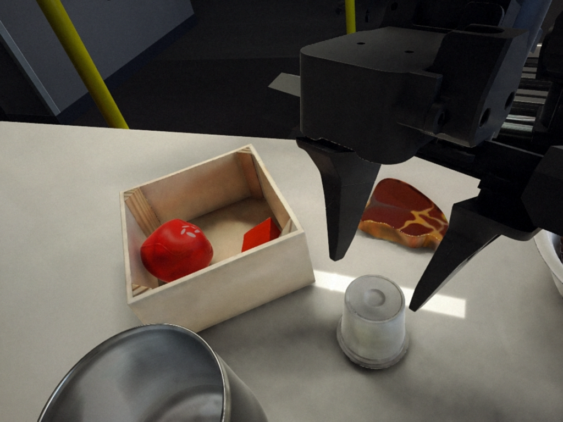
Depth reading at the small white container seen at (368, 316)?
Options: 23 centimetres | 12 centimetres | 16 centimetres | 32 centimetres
23 centimetres
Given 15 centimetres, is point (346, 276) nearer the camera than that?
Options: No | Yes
No
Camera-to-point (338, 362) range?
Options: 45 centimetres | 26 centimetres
26 centimetres
